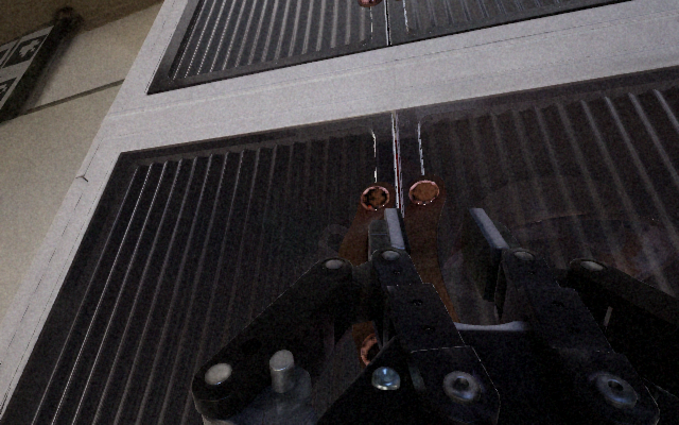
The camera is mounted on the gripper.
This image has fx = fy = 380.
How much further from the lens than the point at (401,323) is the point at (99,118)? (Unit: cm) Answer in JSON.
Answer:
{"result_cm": 98.9}
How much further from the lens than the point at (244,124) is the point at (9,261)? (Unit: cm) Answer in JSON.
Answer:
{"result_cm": 61.1}
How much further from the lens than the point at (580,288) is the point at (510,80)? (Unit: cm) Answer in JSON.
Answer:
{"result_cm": 10.9}
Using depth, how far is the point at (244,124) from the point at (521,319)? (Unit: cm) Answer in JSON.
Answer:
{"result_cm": 21.0}
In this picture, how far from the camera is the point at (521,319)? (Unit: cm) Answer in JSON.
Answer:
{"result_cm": 9.7}
